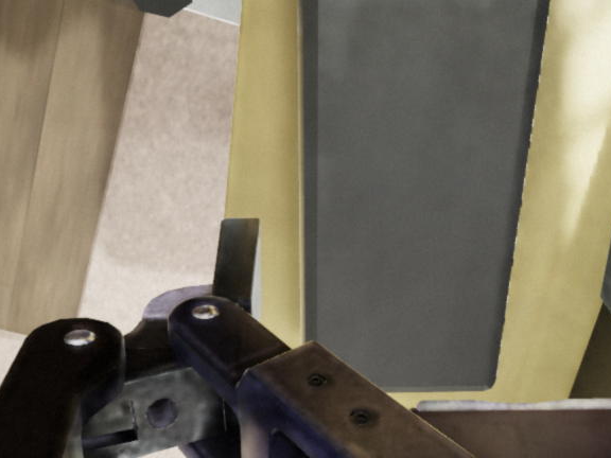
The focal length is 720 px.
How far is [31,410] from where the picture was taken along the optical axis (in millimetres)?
94

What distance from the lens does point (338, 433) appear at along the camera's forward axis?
0.08m

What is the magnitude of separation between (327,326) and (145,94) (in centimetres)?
80.5

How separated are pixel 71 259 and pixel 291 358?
105.6 cm

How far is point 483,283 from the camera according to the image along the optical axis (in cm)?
21.5

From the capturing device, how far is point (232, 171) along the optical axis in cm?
23.5

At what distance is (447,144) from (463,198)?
1.7cm

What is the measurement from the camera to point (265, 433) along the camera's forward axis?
0.310ft

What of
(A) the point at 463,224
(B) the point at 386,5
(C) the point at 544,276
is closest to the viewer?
(B) the point at 386,5

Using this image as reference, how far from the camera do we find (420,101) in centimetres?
19.0

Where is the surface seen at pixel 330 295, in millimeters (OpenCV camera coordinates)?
(8, 20, 217)

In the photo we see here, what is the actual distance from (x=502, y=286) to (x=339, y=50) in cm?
8.7

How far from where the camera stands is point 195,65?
95.1cm

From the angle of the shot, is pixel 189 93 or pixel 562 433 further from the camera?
pixel 189 93

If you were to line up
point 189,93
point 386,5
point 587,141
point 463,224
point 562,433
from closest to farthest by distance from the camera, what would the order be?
point 562,433 < point 386,5 < point 463,224 < point 587,141 < point 189,93

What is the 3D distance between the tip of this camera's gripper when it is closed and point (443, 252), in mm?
40

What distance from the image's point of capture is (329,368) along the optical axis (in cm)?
9.5

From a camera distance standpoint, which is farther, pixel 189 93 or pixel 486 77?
pixel 189 93

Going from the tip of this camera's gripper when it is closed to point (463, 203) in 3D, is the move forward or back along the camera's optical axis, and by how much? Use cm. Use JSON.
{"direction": "forward", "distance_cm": 3.1}

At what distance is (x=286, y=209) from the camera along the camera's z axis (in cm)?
24.1

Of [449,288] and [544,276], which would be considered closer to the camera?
[449,288]

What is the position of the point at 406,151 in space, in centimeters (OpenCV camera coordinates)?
(2.8, -2.1, 19.6)

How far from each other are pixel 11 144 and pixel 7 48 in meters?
0.13

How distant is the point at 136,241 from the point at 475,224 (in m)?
0.92

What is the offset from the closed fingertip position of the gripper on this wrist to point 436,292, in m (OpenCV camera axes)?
(0.010, 0.015, 0.044)

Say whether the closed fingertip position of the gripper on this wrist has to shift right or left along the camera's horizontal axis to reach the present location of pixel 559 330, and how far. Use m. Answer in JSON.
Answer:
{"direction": "right", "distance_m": 0.065}

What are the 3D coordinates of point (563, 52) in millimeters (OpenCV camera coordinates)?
(79, -54, 218)
